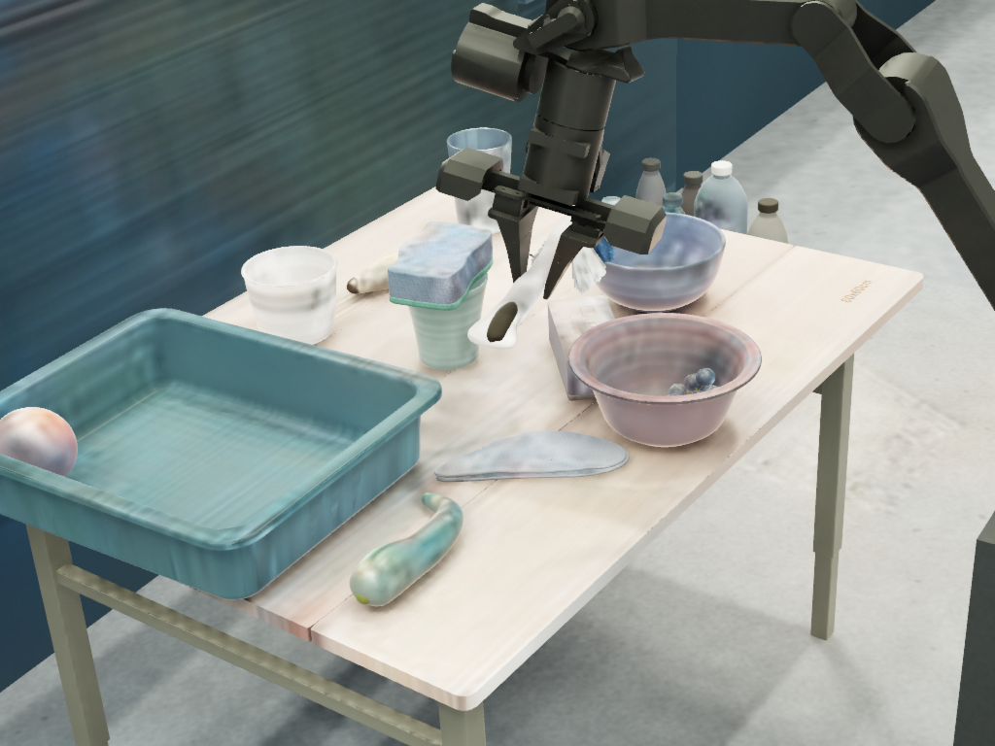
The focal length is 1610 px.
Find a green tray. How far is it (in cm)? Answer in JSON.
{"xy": [183, 431], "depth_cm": 144.4}
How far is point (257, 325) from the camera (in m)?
1.597
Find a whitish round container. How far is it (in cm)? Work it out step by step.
Pixel: (291, 287)
Edges: (247, 292), (336, 296)
Apparent size = √((336 − 247)² + (296 − 292)²) = 89 px
Actual size ≈ 8.6 cm
Depth = focal length × actual size / apparent size = 1610 × 8.6 / 89 = 155.6 cm
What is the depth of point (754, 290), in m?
1.652
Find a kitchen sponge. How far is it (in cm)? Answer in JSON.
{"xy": [463, 257], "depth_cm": 147.1}
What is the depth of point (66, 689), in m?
1.546
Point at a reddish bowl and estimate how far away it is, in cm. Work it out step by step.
Pixel: (624, 392)
Edges: (578, 379), (751, 379)
Apparent size = 751 − 578 = 173 px
Actual size ≈ 14.4 cm
Depth = focal length × actual size / apparent size = 1610 × 14.4 / 173 = 134.0 cm
